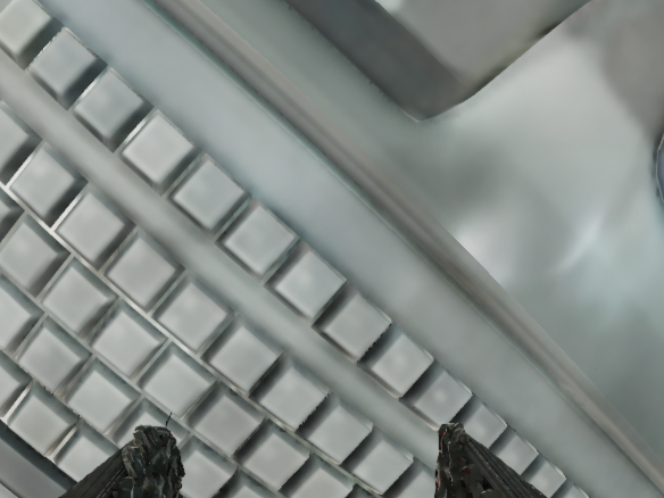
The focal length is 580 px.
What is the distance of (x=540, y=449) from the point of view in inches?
7.66

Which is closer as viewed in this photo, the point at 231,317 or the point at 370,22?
the point at 370,22

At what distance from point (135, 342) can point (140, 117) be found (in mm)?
63

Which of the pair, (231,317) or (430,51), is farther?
(231,317)

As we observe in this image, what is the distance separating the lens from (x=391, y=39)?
13.8 centimetres

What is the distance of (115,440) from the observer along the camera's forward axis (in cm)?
16.0

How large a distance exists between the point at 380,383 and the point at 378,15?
10.7 centimetres

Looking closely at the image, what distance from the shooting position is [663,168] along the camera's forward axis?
0.185m

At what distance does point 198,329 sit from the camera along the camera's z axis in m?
0.160

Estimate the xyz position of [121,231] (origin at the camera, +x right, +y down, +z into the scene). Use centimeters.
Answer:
(-5.8, -0.5, 15.3)

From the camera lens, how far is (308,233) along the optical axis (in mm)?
170

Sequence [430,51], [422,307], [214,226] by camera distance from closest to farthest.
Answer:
[430,51] < [214,226] < [422,307]

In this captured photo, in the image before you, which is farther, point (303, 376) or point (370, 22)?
point (303, 376)

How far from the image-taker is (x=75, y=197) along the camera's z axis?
0.156 metres

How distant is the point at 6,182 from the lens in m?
0.150

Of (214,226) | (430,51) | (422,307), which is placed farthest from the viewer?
(422,307)

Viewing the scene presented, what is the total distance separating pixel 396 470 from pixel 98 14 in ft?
0.546

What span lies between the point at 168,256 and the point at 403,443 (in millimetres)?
95

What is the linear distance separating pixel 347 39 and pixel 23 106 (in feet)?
0.311

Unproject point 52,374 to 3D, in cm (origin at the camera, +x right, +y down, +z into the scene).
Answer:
(-8.0, 3.6, 15.2)

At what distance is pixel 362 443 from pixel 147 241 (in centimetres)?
9.1

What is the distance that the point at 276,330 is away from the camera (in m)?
0.171

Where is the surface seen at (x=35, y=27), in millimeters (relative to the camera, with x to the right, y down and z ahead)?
(-83, -63, 142)
